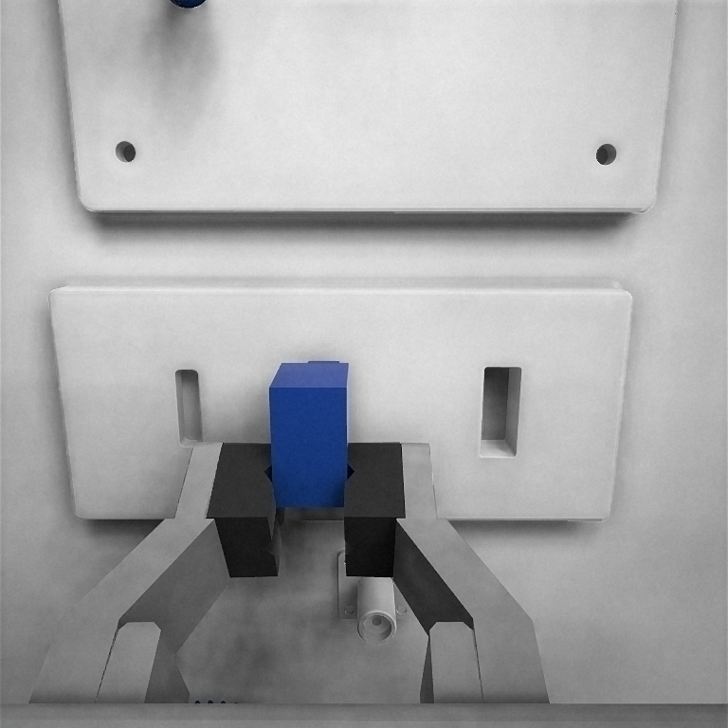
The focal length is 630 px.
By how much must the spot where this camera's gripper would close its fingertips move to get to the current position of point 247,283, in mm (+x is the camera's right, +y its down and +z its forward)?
(-15, -34, 15)

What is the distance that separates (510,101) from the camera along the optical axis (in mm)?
116

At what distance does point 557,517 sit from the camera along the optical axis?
13.6 cm

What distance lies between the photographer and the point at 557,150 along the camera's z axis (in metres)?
0.118

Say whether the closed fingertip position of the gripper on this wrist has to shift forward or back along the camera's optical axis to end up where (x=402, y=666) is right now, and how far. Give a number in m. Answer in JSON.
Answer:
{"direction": "forward", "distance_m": 0.038}

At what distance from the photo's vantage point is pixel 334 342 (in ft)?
0.417

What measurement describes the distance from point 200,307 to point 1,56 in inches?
2.41

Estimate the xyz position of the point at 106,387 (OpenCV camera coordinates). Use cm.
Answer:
(-5.3, 0.5, 12.9)

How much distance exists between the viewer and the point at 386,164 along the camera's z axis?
119 millimetres

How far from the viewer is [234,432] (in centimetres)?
13.2

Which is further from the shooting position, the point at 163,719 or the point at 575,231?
the point at 575,231

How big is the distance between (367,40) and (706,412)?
0.345 feet

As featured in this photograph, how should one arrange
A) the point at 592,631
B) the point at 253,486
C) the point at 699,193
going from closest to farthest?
the point at 253,486 < the point at 699,193 < the point at 592,631

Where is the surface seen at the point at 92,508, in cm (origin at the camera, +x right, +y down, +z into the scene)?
(-5.9, 3.1, 13.6)

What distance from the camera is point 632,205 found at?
12.1 cm

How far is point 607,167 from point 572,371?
4.0 cm

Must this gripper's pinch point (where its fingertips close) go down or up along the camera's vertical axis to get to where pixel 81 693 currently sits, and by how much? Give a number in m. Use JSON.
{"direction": "down", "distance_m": 0.022}

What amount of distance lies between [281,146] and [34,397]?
3.04 inches

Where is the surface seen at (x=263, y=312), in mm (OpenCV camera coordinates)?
(-20, -10, 126)

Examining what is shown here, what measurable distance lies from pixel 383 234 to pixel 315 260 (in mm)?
15

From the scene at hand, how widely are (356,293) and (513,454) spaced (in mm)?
48

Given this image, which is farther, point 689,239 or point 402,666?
point 402,666

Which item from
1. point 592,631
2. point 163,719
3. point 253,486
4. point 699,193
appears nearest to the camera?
point 163,719

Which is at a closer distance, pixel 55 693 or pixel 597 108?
pixel 55 693

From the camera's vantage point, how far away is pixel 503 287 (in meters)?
0.129

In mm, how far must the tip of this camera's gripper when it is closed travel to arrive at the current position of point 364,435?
18

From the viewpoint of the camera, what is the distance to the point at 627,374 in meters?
0.137
